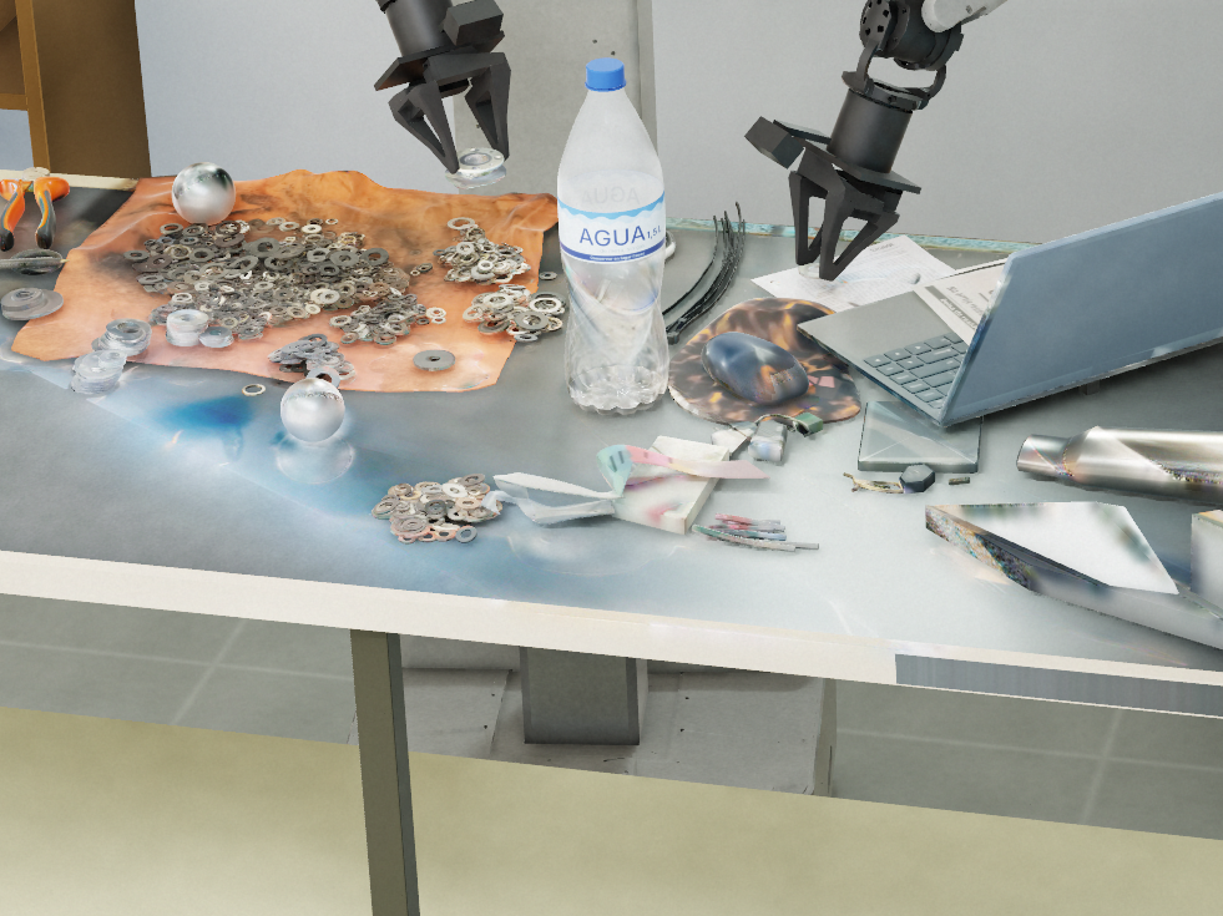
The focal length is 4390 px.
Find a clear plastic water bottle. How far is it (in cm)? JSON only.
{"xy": [604, 160], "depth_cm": 339.0}
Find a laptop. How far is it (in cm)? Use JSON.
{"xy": [1040, 314], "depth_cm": 332.3}
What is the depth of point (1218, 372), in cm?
350.3
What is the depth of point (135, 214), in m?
3.890
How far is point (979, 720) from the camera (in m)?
5.094
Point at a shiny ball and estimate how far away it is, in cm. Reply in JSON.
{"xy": [318, 408], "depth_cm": 345.7}
